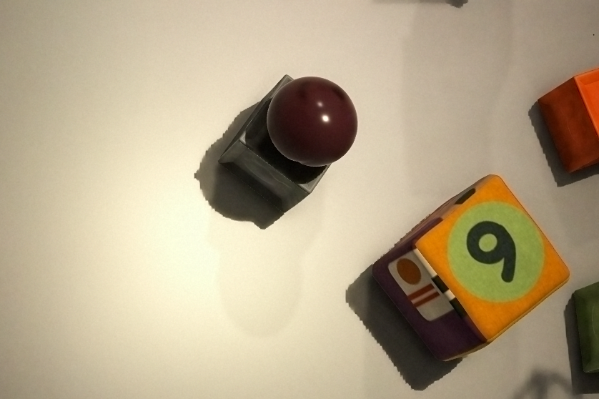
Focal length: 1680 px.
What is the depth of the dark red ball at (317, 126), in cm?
96.8
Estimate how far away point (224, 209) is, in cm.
104.1
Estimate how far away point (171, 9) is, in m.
1.06
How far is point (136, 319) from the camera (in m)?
1.01
